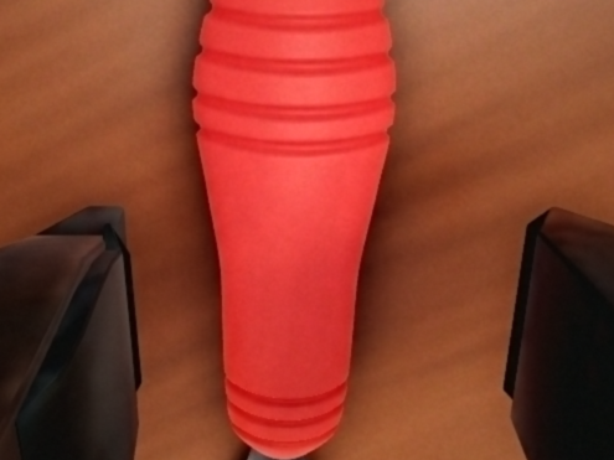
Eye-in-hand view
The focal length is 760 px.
**Question:** Let me know the depth of the red handled fork located at 263,44. (Unit: cm) Leave out the unit.
**Answer:** 8.6

**Question:** Estimate the camera's range to the point at 328,34. (Unit: cm) Leave out the unit.
**Answer:** 8.6

**Question:** I'm wondering how far the point at 486,257 is from the red handled fork located at 263,44. (Unit: cm) Leave out the unit.
**Answer:** 5.1

**Question:** How far from the point at 179,94 is the point at 536,394, in cm? Leave out the unit.
**Answer:** 6.0

**Question:** Judging from the image, how far is the point at 328,34 from the point at 62,342, in cm? Leave out the unit.
**Answer:** 4.7

**Question:** What's the depth to the point at 292,81, in cm? Leave out the unit.
**Answer:** 8.7

**Question:** Depth comparison between the point at 124,52 and the point at 62,342: which is farther?
**Answer:** point at 124,52

